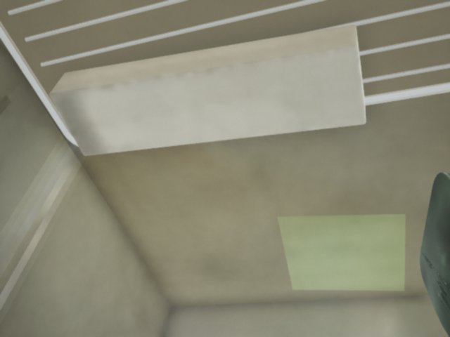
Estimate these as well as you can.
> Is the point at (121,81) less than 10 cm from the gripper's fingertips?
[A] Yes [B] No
A
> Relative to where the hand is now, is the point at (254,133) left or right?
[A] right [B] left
A
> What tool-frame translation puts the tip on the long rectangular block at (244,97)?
1.1 cm right, 0.1 cm up, 5.5 cm forward
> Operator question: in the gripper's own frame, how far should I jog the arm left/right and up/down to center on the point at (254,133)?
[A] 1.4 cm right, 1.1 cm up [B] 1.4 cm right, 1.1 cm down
B
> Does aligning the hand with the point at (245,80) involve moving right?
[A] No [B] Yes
B
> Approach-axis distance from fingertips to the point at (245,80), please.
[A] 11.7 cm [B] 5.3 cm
B
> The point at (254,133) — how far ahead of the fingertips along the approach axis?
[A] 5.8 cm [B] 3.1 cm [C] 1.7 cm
A
